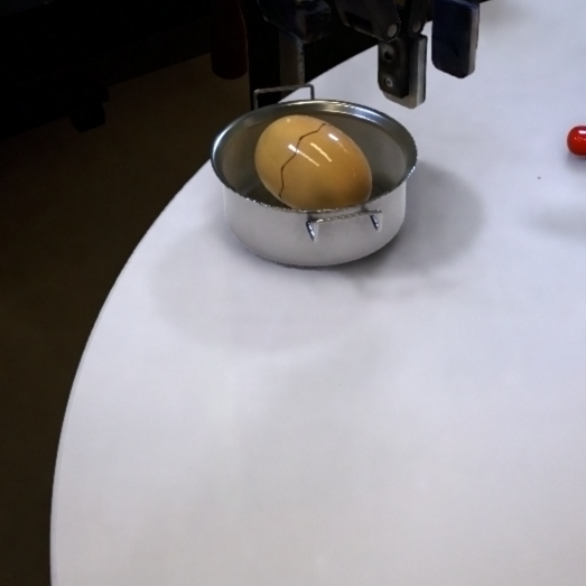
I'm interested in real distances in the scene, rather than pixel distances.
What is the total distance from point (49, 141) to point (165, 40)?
0.281m

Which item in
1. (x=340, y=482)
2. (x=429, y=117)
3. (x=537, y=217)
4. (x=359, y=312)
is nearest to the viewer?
(x=340, y=482)

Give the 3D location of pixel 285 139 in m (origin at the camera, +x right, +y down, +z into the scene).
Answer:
(-0.004, -0.074, 0.723)

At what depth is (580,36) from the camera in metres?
0.890

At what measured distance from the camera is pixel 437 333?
674 mm

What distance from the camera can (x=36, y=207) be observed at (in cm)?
205.7

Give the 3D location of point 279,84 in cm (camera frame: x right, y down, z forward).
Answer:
(-0.9, -14.5, 103.5)

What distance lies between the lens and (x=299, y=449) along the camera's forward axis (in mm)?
617

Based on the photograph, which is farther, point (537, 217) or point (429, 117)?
point (429, 117)

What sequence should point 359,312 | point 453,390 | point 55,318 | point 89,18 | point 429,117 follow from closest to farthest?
point 453,390 < point 359,312 < point 429,117 < point 89,18 < point 55,318

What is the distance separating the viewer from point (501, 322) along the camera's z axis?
0.679m

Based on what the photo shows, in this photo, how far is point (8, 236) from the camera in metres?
2.004

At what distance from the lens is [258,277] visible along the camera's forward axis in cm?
70.9

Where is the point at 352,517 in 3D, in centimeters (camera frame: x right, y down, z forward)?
(2.3, 8.7, 58.6)

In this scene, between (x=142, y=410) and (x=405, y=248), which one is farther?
(x=405, y=248)

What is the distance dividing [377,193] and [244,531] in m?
0.238

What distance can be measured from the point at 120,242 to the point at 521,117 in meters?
1.224

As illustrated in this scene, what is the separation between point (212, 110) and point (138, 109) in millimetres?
112

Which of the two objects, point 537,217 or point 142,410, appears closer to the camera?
point 142,410

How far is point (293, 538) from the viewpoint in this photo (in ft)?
1.898

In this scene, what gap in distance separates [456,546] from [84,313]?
1340mm

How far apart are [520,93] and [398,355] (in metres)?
0.240

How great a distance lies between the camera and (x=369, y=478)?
0.603m
